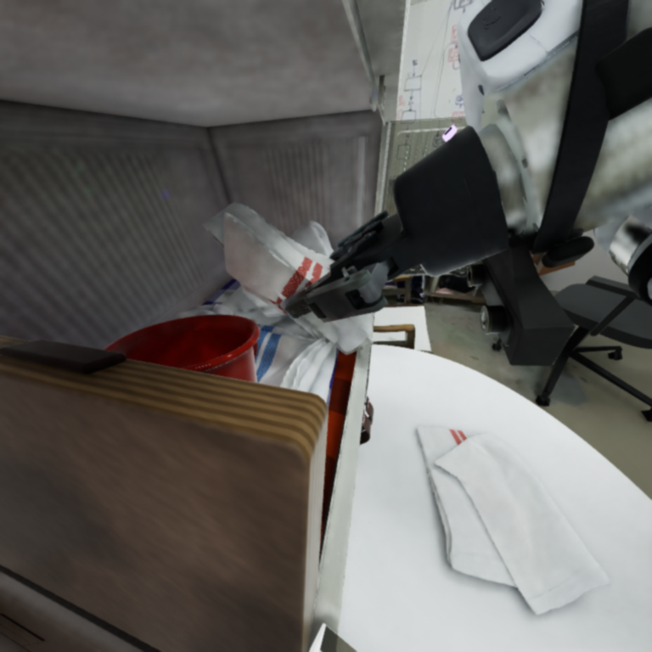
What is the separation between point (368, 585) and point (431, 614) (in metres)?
0.086

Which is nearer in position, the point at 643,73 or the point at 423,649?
the point at 643,73

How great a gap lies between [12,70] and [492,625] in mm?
681

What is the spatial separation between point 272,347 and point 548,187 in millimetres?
225

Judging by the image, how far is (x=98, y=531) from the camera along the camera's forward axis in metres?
0.095

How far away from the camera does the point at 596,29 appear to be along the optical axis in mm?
74

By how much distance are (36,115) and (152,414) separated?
293mm

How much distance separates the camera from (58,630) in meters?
0.111

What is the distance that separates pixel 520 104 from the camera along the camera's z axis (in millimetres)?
89

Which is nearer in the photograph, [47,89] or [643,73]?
[643,73]

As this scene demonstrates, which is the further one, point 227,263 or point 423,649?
point 423,649

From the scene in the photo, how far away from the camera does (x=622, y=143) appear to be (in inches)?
3.06

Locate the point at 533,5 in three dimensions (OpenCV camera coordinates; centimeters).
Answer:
(9.2, -14.2, 9.3)

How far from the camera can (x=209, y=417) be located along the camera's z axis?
2.55 inches

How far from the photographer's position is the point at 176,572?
0.088m

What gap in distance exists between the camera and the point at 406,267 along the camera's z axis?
0.448 feet

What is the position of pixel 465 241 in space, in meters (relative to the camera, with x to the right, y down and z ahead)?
(0.078, -0.047, 0.118)
